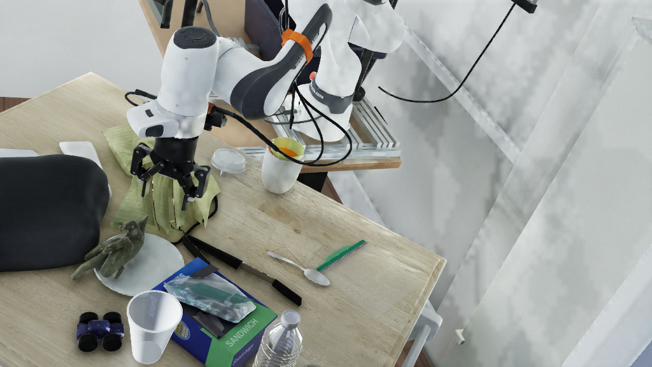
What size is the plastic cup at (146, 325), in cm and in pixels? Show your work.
True size ≈ 11.5 cm
Edges: (132, 352), (165, 291)
Apparent size = √((165 − 132)² + (352 − 291)²) = 69 px
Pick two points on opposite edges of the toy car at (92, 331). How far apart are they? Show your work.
True size ≈ 7.5 cm
Edges: (76, 331), (123, 331)
Apparent size = 123 − 76 = 47 px
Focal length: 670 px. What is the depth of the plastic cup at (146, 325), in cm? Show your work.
Distance = focal length × true size / apparent size = 670 × 11.5 / 69 = 111.7 cm
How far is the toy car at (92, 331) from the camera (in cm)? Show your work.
Distance = focal length × true size / apparent size = 670 × 7.5 / 47 = 106.9 cm
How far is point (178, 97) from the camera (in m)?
1.11
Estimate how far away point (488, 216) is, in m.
2.22
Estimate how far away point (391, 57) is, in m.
2.83
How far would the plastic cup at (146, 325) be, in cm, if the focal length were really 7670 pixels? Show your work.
Distance = focal length × true size / apparent size = 7670 × 11.5 / 69 = 1278.3 cm
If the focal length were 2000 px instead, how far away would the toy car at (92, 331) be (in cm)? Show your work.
Distance = focal length × true size / apparent size = 2000 × 7.5 / 47 = 319.1 cm
